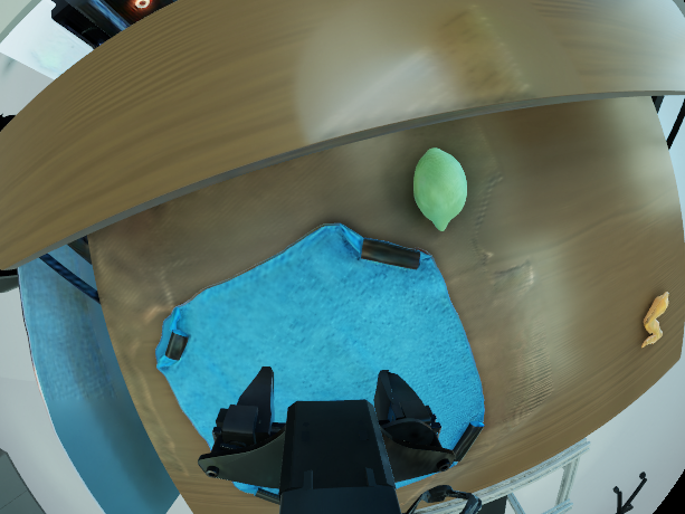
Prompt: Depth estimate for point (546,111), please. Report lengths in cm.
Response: Estimated at 24.4 cm.

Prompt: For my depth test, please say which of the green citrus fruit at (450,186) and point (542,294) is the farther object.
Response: That would be point (542,294).

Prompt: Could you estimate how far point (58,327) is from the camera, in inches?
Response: Around 10.6 in.

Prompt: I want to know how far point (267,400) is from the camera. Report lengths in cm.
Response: The camera is 12.4 cm from point (267,400).

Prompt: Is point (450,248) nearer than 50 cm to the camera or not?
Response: Yes

